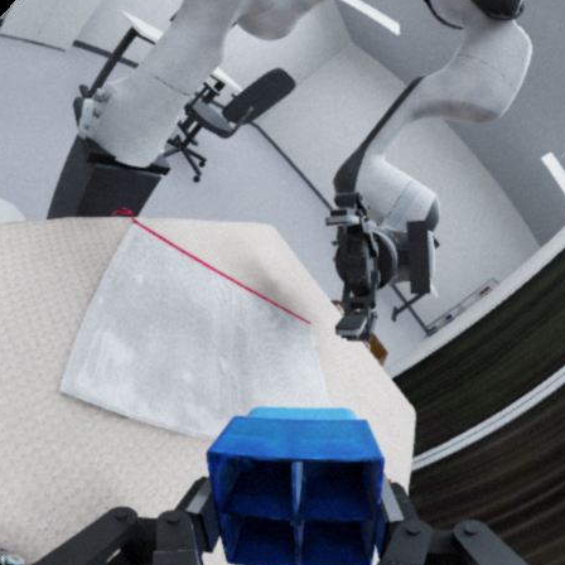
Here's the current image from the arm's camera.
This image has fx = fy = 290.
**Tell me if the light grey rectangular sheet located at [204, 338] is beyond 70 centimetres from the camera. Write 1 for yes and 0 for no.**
0

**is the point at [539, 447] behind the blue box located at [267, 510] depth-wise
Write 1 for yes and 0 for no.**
1

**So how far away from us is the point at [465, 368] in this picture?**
64.8 centimetres.

